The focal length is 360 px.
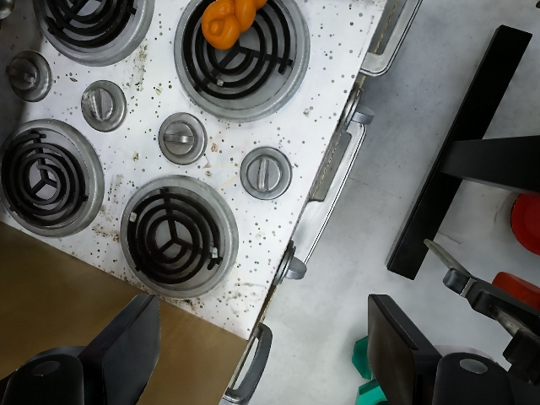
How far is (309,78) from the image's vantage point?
0.340 meters

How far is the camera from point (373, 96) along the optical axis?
33.90 inches

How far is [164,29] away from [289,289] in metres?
0.756

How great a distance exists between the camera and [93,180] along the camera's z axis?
1.276 ft

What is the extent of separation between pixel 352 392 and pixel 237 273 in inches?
31.13

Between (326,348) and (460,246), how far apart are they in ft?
1.439

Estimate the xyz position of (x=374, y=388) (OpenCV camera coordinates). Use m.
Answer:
(0.217, 0.387, 0.742)

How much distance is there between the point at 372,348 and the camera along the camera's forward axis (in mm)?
104

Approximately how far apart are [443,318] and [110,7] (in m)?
0.948

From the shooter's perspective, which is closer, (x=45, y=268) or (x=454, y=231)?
(x=45, y=268)

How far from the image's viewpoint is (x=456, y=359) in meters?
0.068

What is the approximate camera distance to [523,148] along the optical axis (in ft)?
1.557

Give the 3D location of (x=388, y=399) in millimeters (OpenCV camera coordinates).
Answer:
(30, 50, 91)

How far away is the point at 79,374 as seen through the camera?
65mm

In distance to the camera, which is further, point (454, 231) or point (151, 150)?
point (454, 231)

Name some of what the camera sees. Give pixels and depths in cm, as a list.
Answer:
- hob knob [266,170]: 34.0 cm

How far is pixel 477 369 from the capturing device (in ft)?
0.208
